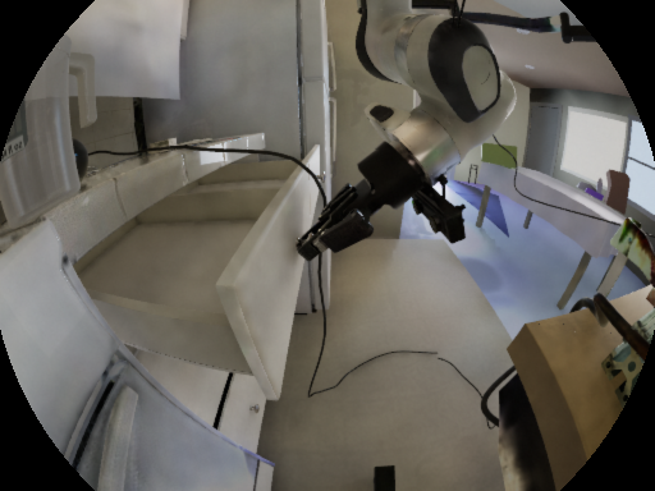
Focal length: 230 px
1. Could you figure out which of the surface at (374, 166) and the surface at (416, 19) is farther away?
The surface at (374, 166)
2. Could you figure out which of the surface at (340, 486) and the surface at (342, 142) is farther away?
The surface at (342, 142)
3. Could you figure out which of the surface at (275, 221) and the surface at (215, 214) is farther away?
The surface at (215, 214)
4. distance the surface at (168, 203) and the surface at (275, 221)
(Unit: m)
0.448 meters
5. How far off is the surface at (342, 142) from the surface at (374, 166), in m?
1.503 meters
